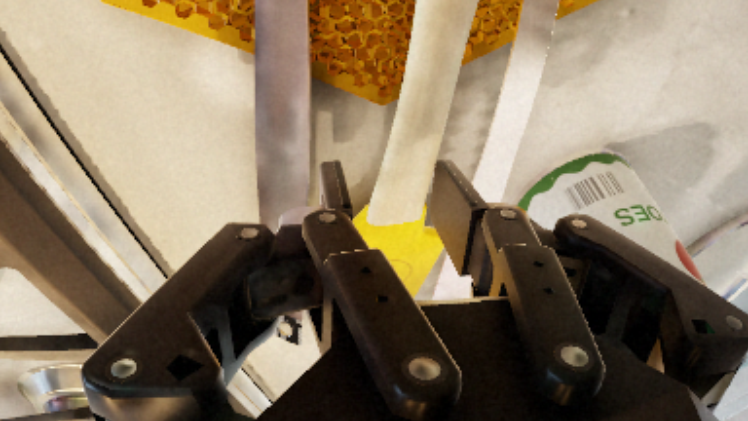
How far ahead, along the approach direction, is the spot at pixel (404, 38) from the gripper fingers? About 8 mm.
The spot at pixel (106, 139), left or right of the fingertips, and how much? Left by 96 mm.
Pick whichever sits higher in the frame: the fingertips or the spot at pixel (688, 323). The fingertips.
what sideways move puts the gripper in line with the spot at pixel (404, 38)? Right by 5 mm.
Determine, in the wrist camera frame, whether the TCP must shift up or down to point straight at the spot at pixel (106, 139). Up.
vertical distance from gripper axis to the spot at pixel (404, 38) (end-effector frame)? Up by 48 mm.
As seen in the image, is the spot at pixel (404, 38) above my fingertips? Yes.
